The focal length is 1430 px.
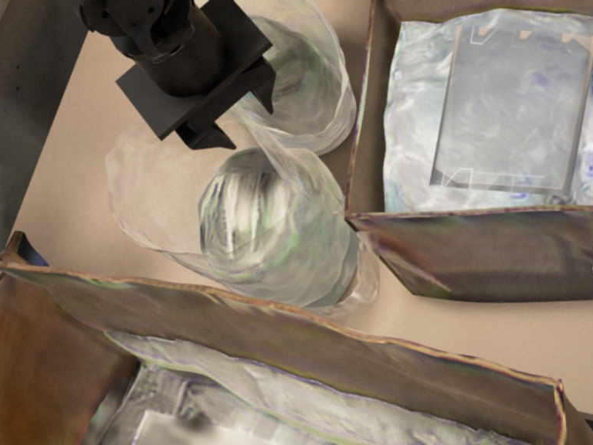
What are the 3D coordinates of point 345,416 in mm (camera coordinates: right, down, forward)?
(39, 156, 1145)

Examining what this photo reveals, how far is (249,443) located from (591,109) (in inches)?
16.32

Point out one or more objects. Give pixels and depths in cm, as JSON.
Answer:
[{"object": "flat translucent rectangle", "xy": [490, 89], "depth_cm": 102.5}]

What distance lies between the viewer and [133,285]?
3.424 ft

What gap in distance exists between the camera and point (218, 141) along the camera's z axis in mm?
1036

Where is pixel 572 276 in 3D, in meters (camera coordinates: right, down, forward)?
(0.201, 0.039, 1.046)

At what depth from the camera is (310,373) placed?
112.8cm

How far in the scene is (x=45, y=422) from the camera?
1204 mm

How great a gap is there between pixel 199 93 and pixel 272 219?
140 millimetres

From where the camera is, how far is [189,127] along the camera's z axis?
1.003 m

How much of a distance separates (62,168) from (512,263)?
0.483 metres

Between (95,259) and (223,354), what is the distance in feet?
0.617

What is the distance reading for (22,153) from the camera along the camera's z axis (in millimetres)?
1535

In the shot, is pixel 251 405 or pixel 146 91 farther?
pixel 251 405

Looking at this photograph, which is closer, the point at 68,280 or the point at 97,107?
the point at 68,280

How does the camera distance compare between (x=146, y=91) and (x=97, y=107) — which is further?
(x=97, y=107)

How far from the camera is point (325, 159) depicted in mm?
1223

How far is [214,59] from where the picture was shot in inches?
38.35
